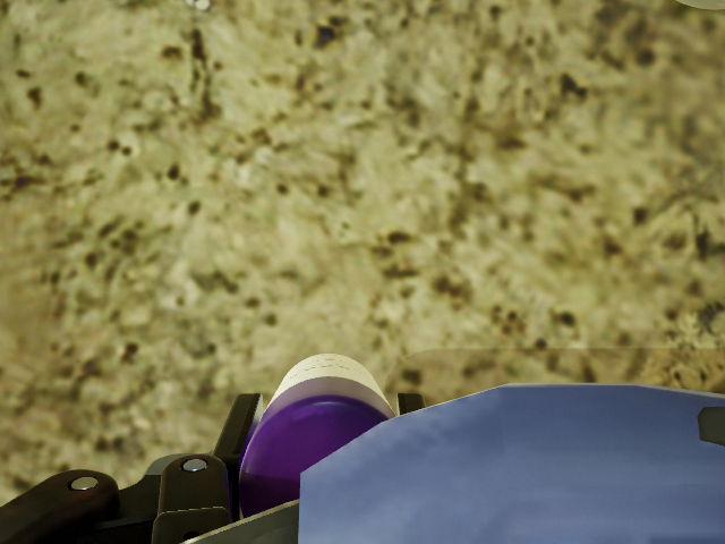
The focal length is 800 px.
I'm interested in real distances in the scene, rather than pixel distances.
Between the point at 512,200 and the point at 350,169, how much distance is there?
0.060 metres

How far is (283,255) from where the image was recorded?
291 millimetres

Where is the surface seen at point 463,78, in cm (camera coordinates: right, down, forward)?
(3.7, -7.1, 29.4)

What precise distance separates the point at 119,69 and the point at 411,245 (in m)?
0.126

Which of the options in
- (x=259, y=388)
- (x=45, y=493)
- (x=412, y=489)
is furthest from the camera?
(x=259, y=388)

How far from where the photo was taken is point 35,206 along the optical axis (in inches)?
11.46

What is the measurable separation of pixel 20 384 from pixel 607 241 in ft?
0.720

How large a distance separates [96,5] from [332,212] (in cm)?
11.6

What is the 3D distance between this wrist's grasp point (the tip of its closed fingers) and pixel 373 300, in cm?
10.1

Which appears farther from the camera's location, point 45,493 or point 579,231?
point 579,231

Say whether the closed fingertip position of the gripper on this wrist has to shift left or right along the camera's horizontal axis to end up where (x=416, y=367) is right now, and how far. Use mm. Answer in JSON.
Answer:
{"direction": "right", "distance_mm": 27}

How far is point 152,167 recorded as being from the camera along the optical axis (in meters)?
0.292

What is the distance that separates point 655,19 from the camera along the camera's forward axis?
0.296 meters

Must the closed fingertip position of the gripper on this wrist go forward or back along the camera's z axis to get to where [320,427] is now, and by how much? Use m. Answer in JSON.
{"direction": "back", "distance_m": 0.046}

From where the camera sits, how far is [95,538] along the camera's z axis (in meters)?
0.137

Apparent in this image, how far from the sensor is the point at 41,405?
0.944 feet

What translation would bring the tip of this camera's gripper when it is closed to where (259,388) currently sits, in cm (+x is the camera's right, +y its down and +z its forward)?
(-2.9, 0.3, 9.5)

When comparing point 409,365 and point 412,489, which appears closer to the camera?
point 412,489

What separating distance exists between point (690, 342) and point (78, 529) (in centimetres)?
23.0

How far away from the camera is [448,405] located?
4.0cm

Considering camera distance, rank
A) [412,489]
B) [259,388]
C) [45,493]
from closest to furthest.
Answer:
[412,489], [45,493], [259,388]

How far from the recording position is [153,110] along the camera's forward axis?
0.293 meters

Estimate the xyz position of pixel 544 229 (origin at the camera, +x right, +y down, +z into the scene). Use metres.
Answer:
(0.067, -0.016, 0.292)

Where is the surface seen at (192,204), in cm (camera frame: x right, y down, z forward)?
(-6.2, -2.5, 29.2)

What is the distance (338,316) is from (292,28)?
0.108 m

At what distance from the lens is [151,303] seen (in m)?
0.290

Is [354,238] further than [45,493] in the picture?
Yes
